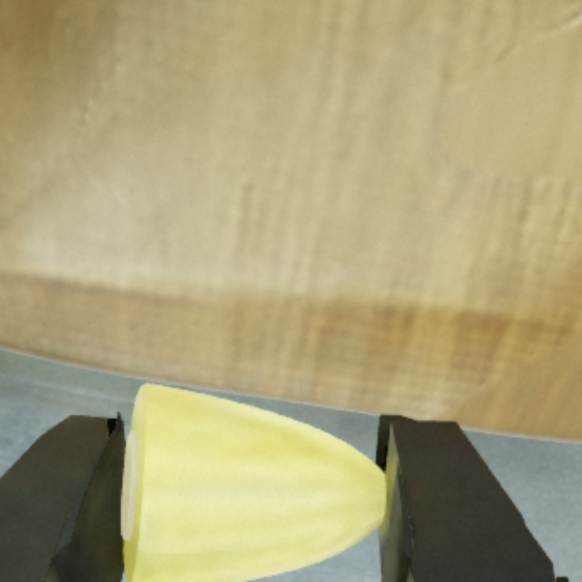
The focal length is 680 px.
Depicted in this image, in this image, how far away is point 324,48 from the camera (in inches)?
6.09

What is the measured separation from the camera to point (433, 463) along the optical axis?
0.088m

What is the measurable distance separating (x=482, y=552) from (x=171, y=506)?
38mm

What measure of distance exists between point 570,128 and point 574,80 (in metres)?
0.013

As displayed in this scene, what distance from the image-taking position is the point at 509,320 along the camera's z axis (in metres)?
0.196

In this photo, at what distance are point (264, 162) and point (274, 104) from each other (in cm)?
1.6

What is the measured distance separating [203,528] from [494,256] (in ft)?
0.417

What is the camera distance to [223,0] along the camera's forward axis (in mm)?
150

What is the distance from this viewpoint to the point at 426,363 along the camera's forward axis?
0.208 m

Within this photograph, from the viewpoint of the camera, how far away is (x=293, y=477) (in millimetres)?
91

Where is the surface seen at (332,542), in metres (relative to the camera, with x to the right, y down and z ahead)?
(0.006, 0.036, 0.094)

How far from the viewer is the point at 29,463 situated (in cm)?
8.8

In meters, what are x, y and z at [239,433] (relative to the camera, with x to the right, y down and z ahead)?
(-0.007, 0.019, 0.091)

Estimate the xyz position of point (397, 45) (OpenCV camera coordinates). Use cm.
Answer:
(2.5, -5.8, 15.2)

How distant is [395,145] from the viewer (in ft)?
0.550

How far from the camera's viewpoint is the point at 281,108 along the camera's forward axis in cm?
16.5

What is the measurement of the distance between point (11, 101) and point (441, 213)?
121mm
